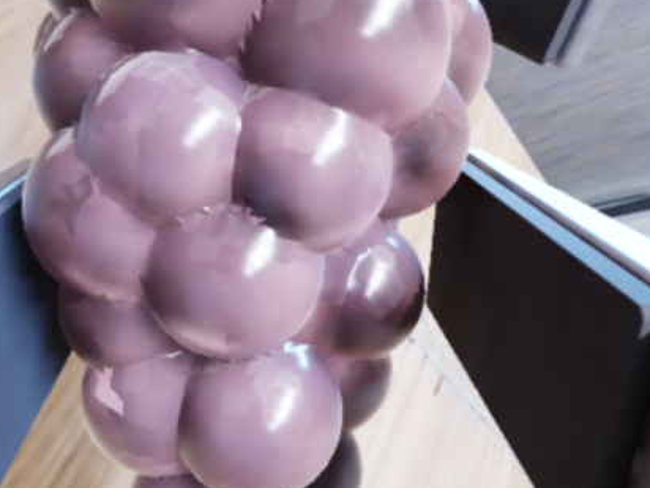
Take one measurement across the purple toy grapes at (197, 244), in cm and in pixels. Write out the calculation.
Real size: about 4.5 cm
Edge pixels: (29, 244), (410, 244)
Size in pixels = 410 - 29 = 381 px
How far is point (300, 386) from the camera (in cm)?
6.1
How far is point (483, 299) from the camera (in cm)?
7.5
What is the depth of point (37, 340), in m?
0.075
